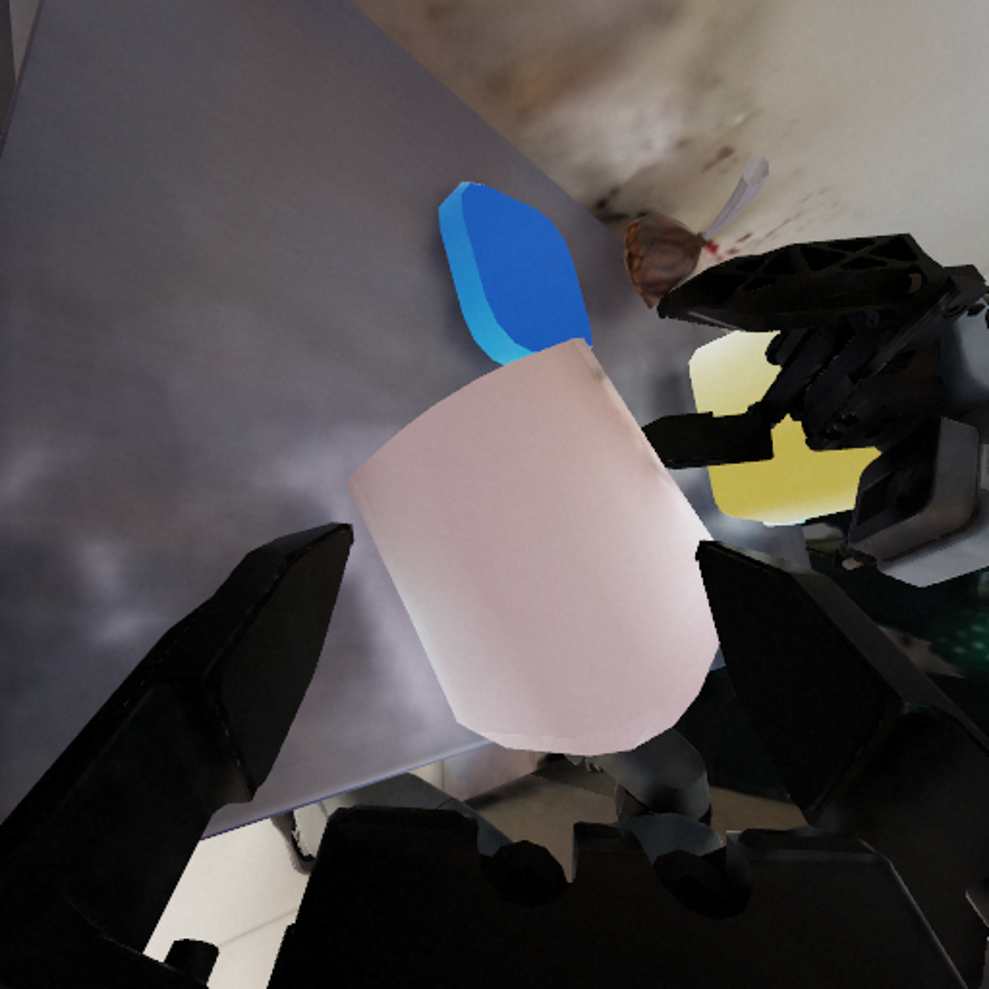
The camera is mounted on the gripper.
- left or right from the jaws to the knotted bag at pixel x=671, y=246: right
- the pale pink food box at pixel x=574, y=532 sideways distance from gripper (centimetres; count left as positive): -1.4
- lateral and vertical fingertip move to the spot at x=483, y=242 (centimetres; use signs: + is left and down): 2.2, -6.3
- gripper tip distance to the spot at x=819, y=395 (centimetres): 16.3
- Fingers up or down in cam image for the knotted bag at pixel x=671, y=246: up
